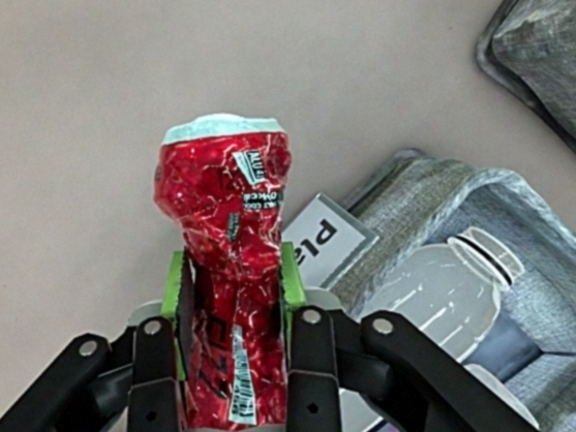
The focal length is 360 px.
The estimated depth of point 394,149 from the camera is 0.32 m.
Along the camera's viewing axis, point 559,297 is 0.34 m out.
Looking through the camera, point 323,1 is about 0.29 m away.
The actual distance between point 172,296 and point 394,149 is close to 0.24 m.
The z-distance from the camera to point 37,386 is 0.09 m.
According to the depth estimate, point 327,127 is 0.31 m from the camera.
